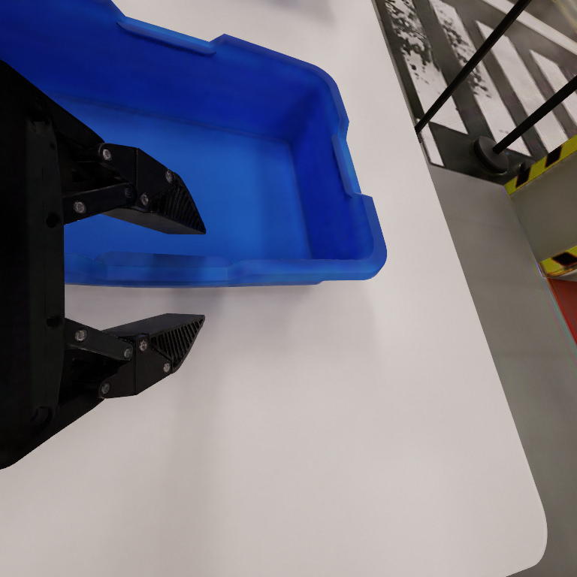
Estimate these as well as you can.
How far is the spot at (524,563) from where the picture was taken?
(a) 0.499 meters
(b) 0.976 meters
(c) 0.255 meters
c
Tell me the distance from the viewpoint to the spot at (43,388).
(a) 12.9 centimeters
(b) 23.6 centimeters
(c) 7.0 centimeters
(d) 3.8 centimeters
c
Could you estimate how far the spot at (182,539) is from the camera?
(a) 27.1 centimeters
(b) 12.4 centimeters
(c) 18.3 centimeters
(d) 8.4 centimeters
c
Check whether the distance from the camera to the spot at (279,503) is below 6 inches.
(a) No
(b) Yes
a
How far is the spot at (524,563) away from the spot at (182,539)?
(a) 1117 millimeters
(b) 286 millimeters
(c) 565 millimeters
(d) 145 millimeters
b
